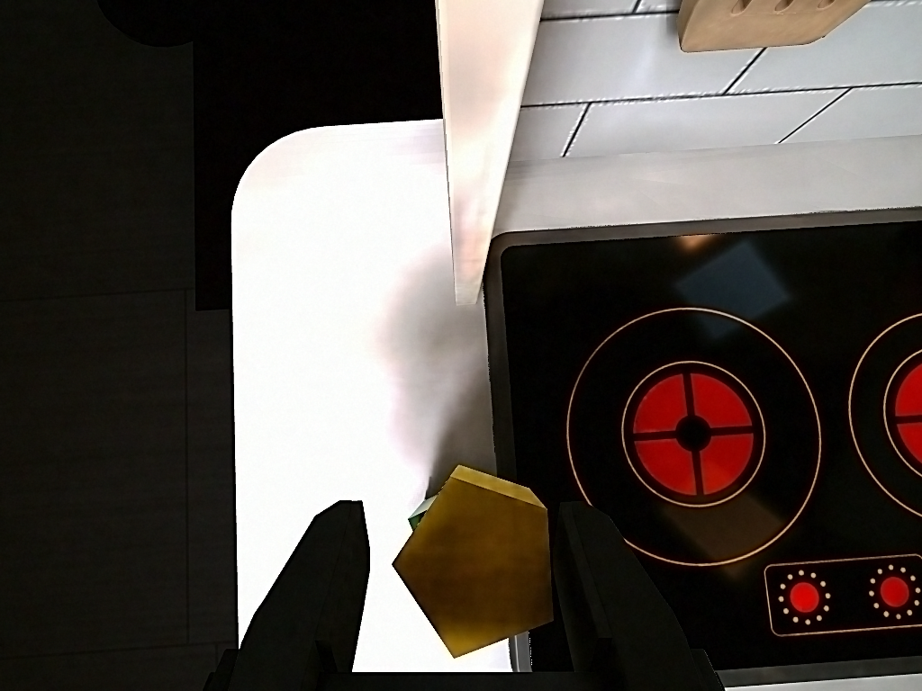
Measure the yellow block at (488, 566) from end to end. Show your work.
True size ~ 3.7 cm
Endpoints: (439, 492), (531, 629)
Size in pixels = sqrt((531 - 439)**2 + (629 - 492)**2) = 165 px
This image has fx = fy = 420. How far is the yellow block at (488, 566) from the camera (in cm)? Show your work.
Distance from the camera = focal length * true size / size in pixels = 420 * 3.7 / 165 = 9.4 cm
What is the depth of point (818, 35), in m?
0.10
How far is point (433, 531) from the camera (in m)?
0.10
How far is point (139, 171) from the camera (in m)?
0.77
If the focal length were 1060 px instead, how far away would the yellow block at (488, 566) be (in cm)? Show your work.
Distance from the camera = focal length * true size / size in pixels = 1060 * 3.7 / 165 = 23.8 cm
